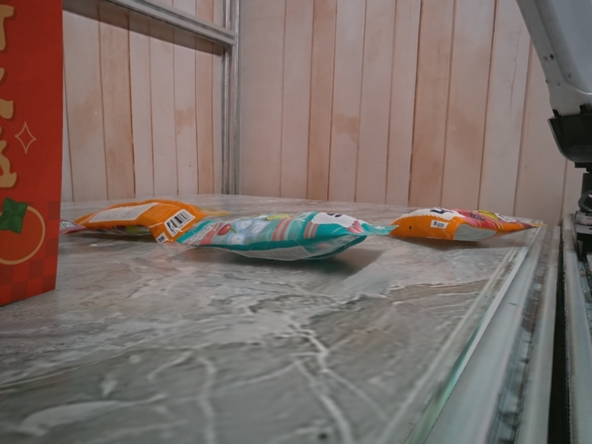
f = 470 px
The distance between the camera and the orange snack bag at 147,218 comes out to 46cm.
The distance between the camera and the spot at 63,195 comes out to 81cm.
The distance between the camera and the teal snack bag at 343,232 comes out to 33cm.
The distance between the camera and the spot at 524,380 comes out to 24cm.
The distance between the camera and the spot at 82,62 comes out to 83cm.
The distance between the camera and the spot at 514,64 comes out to 87cm.
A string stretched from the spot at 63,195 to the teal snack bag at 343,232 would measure 65cm.
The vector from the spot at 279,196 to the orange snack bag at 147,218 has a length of 68cm.
